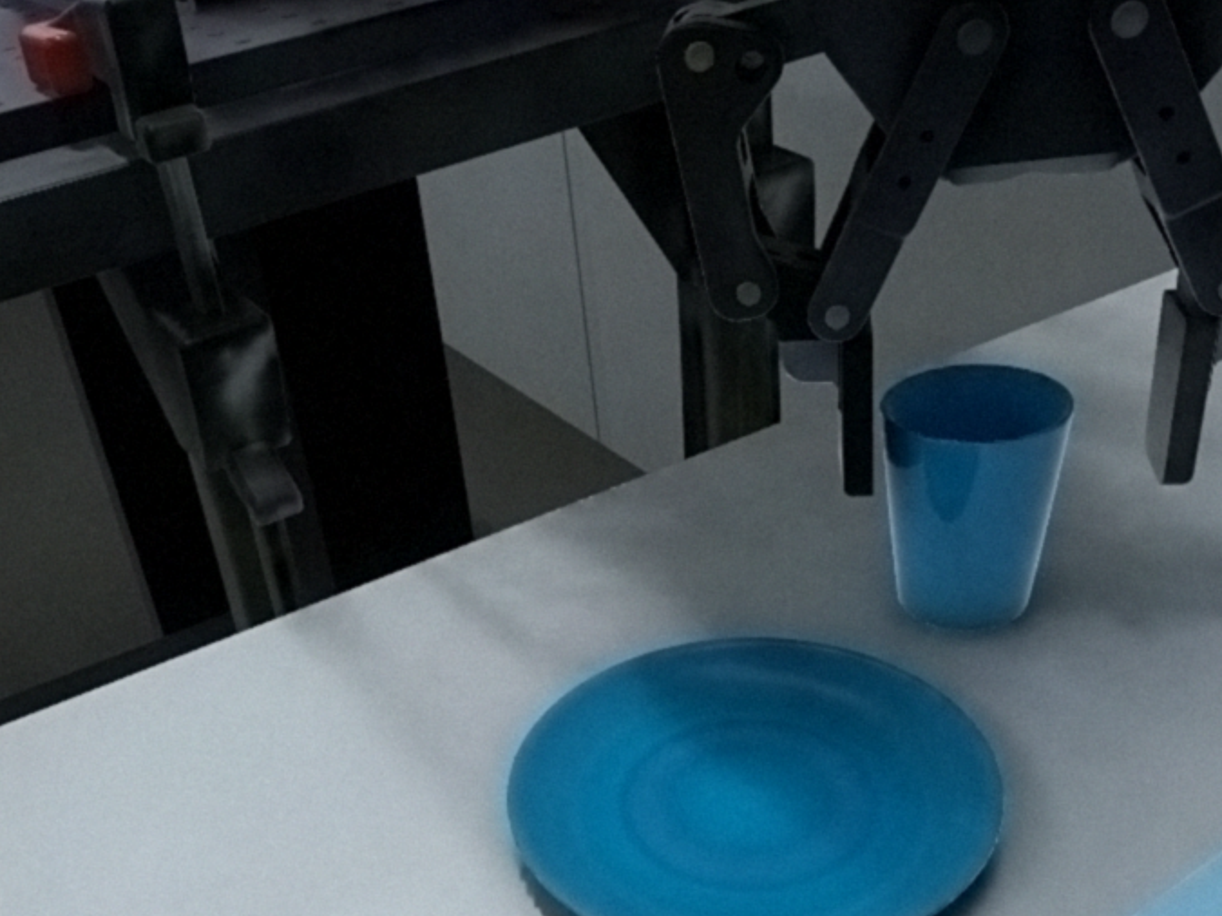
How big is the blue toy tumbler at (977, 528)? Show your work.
True size ≈ 6.3 cm
Edges: (977, 363), (977, 629)
Apparent size = 629 - 363 = 266 px
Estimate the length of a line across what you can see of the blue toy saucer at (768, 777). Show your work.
True size ≈ 9.8 cm
Edges: (507, 801), (1004, 801)
Apparent size = 1004 - 507 = 497 px
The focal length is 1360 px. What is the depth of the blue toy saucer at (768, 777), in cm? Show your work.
Depth = focal length × true size / apparent size = 1360 × 9.8 / 497 = 26.8 cm
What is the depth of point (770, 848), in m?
0.27
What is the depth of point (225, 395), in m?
0.36
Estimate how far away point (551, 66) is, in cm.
40.0
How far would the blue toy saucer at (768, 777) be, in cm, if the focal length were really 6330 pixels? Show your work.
Depth = focal length × true size / apparent size = 6330 × 9.8 / 497 = 124.8 cm
